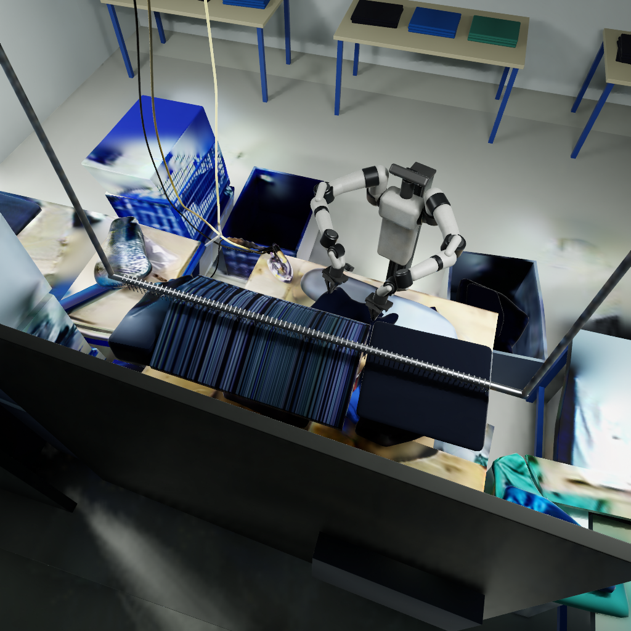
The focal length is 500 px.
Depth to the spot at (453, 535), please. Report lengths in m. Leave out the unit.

1.31

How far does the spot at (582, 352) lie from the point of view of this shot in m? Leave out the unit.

2.39

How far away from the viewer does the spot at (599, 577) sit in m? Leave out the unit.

1.18

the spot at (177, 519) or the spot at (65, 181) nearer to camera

spot at (65, 181)

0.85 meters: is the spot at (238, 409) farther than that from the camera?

yep

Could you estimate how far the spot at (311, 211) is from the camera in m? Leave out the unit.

3.32

